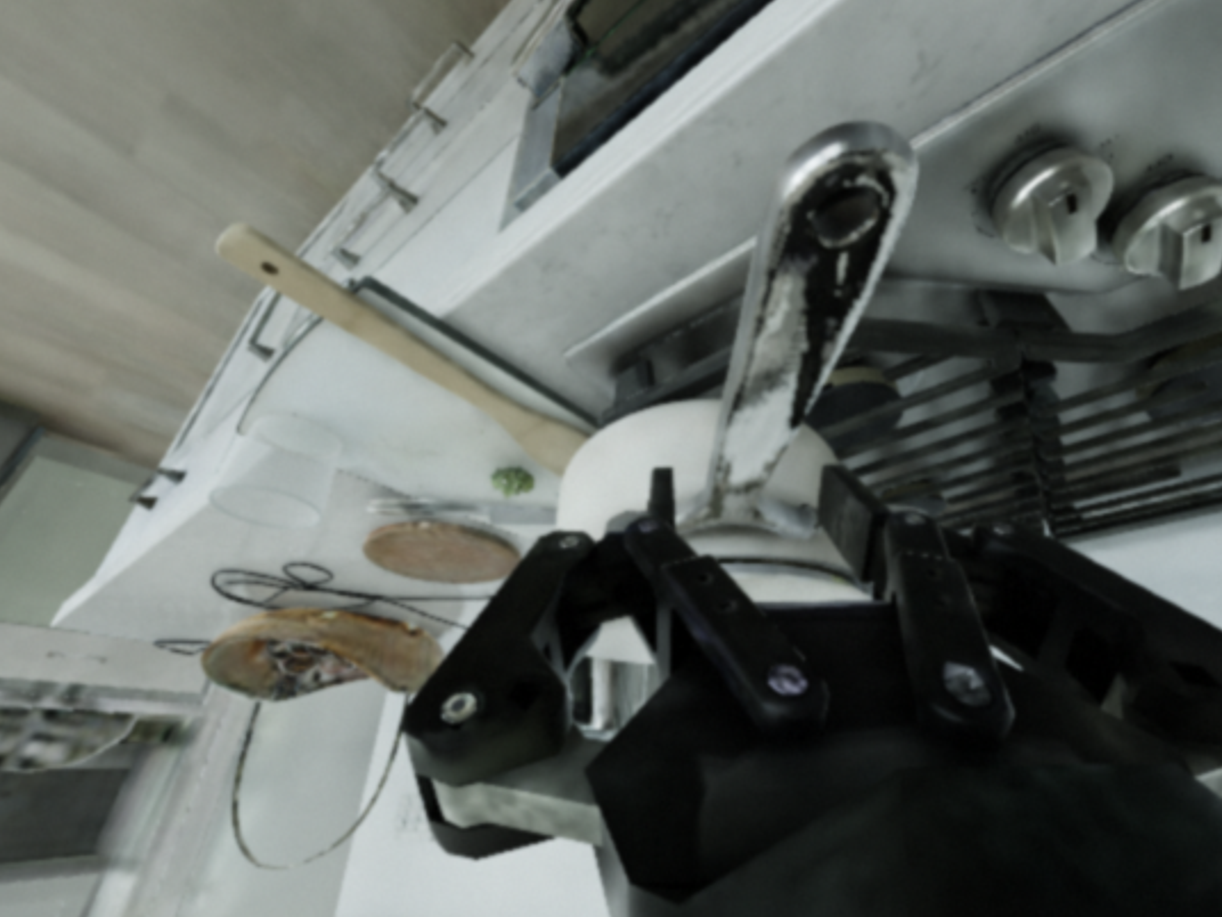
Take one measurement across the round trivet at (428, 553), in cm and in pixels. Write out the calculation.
Physical size ~ 18.2 cm
Endpoints: (363, 553), (519, 553)
Size in the image = 519 - 363 = 156 px
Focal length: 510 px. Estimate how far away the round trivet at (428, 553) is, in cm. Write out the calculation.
Depth = focal length * physical size / size in the image = 510 * 18.2 / 156 = 59.5 cm
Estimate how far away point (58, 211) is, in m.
1.207
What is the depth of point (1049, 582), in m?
0.107
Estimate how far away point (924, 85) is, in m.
0.216
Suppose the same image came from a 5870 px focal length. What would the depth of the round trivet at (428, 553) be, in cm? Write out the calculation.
Depth = focal length * physical size / size in the image = 5870 * 18.2 / 156 = 684.8 cm
